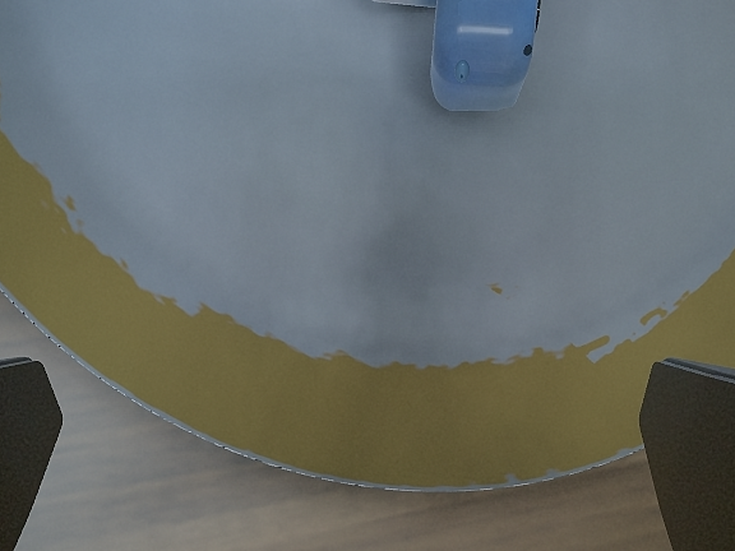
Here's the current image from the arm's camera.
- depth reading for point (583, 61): 22.9 cm
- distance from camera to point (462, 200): 22.0 cm
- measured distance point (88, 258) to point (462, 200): 8.8 cm
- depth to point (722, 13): 23.8 cm
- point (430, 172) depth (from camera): 21.9 cm
